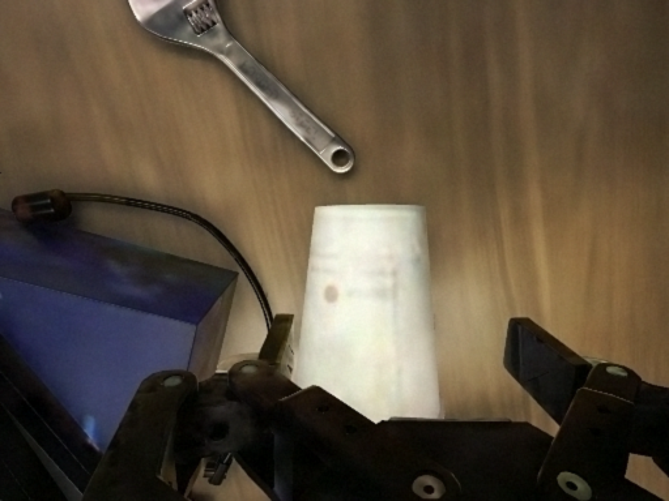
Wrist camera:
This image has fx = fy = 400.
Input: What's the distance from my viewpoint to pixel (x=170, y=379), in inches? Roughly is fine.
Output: Approximately 4 in.
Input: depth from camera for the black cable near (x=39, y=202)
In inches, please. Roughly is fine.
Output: Approximately 9 in.
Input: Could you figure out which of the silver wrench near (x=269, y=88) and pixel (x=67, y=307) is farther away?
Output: The silver wrench near (x=269, y=88).
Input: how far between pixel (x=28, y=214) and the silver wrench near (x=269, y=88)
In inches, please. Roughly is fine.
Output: Approximately 6 in.
